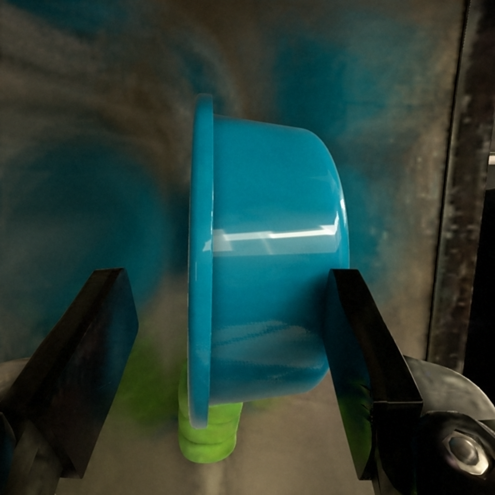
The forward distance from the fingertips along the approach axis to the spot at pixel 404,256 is 6 cm.
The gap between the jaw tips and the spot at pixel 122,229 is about 9 cm.
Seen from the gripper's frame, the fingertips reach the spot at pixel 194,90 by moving 2 cm to the left, 4 cm up and 12 cm forward.
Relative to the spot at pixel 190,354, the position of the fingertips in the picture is higher.
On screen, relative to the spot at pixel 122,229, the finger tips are lower.
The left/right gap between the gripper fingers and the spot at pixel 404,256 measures 8 cm to the right.
